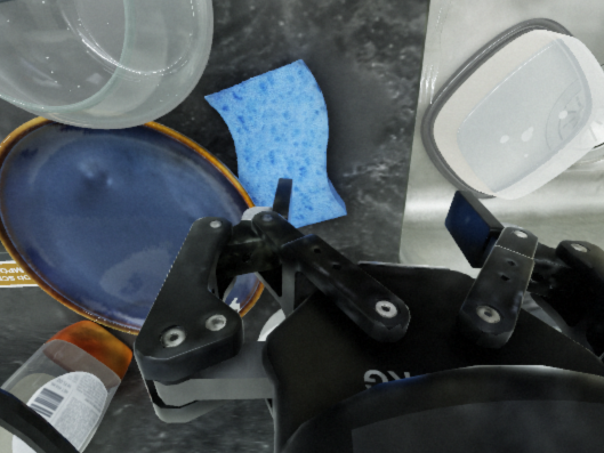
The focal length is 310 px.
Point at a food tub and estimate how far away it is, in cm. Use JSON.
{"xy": [518, 121], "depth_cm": 31.0}
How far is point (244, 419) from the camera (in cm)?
32.3
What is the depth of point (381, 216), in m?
0.269
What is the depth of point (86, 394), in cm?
30.1
